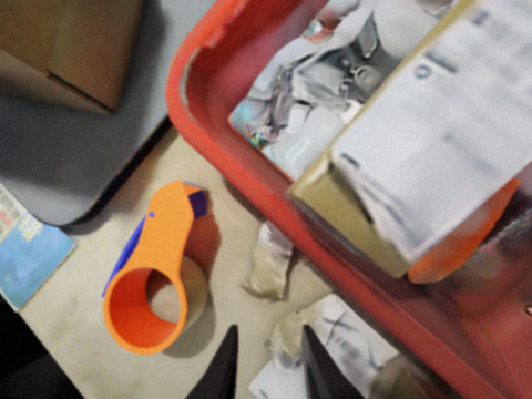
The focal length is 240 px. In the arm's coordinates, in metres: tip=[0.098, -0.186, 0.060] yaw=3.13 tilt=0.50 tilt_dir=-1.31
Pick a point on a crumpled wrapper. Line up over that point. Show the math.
Crumpled wrapper: at (278, 248)
Where the gripper would land: (283, 275)
Gap right in the image ≈ -0.004 m
Gap up in the image ≈ 0.028 m
Image right, in the arm's axes = (cos(yaw), sin(yaw)) = (cos(3.13), sin(3.13)) = (-1.000, 0.012)
Image up, in the arm's axes = (-sin(yaw), cos(yaw)) = (-0.012, -1.000)
Move = gap right × image right + gap up × image up = -0.004 × (-1.000, 0.012) + 0.028 × (-0.012, -1.000) = (0.004, -0.028) m
Goal = tip + move = (0.098, -0.186) + (0.004, -0.028) = (0.102, -0.214) m
Distance to move = √(0.004² + (-0.028)²) = 0.028 m
Lined up before the move (within 0.02 m)? 0.028 ≥ 0.02, so no
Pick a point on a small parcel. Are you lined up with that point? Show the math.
Small parcel: at (469, 126)
Where the gripper would land: (283, 275)
Gap right in the image ≈ 0.095 m
Gap up in the image ≈ 0.100 m
Image right, in the arm's axes = (cos(yaw), sin(yaw)) = (cos(3.13), sin(3.13)) = (-1.000, 0.012)
Image up, in the arm's axes = (-sin(yaw), cos(yaw)) = (-0.012, -1.000)
Move = gap right × image right + gap up × image up = 0.095 × (-1.000, 0.012) + 0.100 × (-0.012, -1.000) = (-0.096, -0.099) m
Goal = tip + move = (0.098, -0.186) + (-0.096, -0.099) = (0.002, -0.285) m
Distance to move = √((-0.096)² + (-0.099)²) = 0.138 m
Lined up (within 0.02 m)? 0.138 ≥ 0.02, so no
